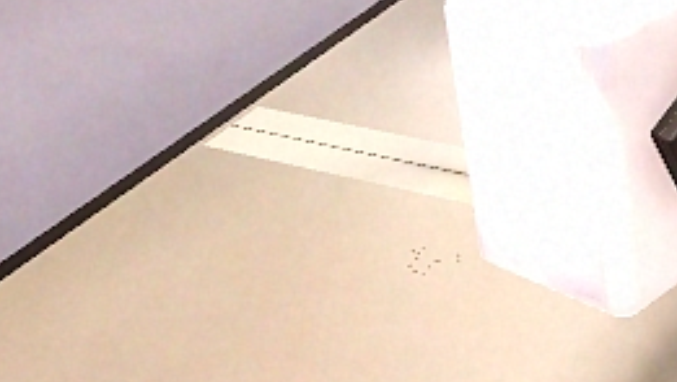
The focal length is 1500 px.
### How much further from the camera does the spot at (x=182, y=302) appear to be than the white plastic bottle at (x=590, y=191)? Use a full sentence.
The additional distance from the camera to the spot at (x=182, y=302), beyond the white plastic bottle at (x=590, y=191), is 22 centimeters.

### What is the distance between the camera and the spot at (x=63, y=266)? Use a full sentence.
The image puts the spot at (x=63, y=266) at a depth of 60 centimeters.

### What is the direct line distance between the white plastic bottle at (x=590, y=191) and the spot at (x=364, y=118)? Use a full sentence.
The spot at (x=364, y=118) lies at a distance from the white plastic bottle at (x=590, y=191) of about 33 centimeters.

